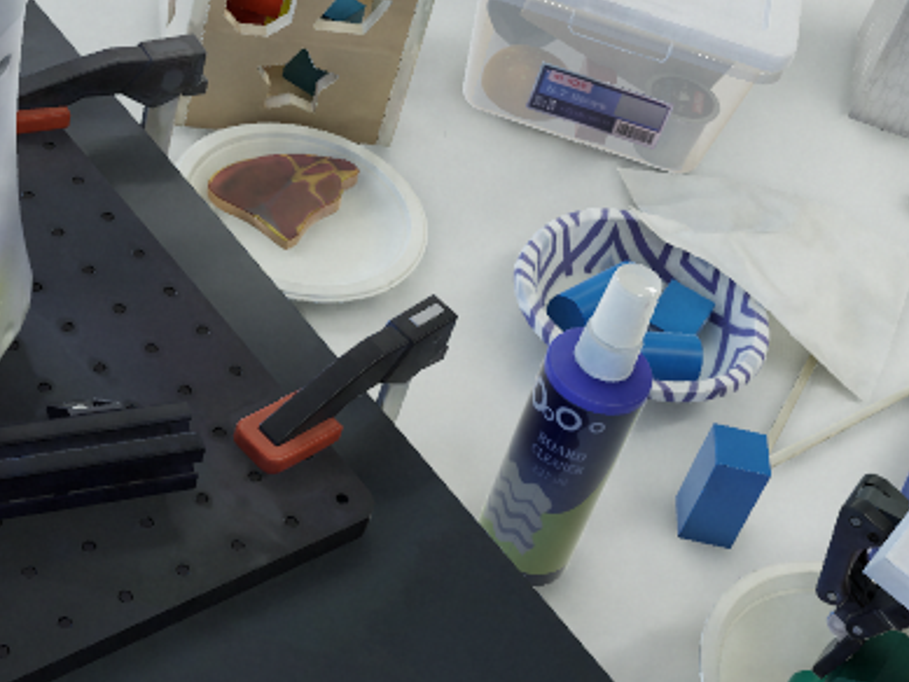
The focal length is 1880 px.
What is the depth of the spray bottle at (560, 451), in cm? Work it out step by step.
True size ≈ 4.9 cm
Edge pixels: (514, 431), (609, 474)
Size in the image = √((609 - 514)² + (474 - 431)²) = 104 px
Distance = focal length × true size / size in the image = 1880 × 4.9 / 104 = 88.6 cm
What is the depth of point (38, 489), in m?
0.703
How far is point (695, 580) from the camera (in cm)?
97.2
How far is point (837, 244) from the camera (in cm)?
119.3
